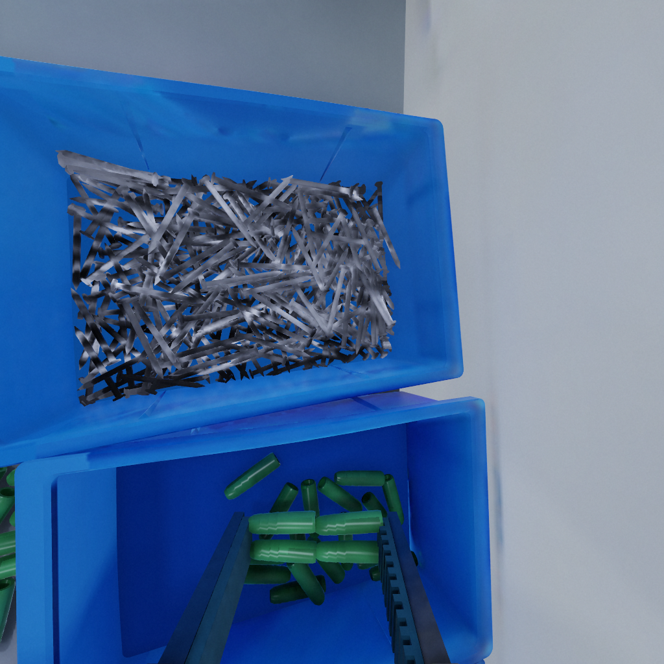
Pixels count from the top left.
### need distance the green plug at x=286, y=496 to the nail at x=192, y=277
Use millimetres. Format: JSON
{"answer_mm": 97}

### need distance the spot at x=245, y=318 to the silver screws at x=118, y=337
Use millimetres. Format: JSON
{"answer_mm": 46}

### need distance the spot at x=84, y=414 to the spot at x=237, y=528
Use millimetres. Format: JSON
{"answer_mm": 62}

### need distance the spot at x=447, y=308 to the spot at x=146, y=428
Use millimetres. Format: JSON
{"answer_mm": 103}

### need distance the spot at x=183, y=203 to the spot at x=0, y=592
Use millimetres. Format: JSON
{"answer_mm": 149}

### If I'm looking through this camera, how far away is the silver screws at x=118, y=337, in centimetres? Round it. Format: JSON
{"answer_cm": 11}

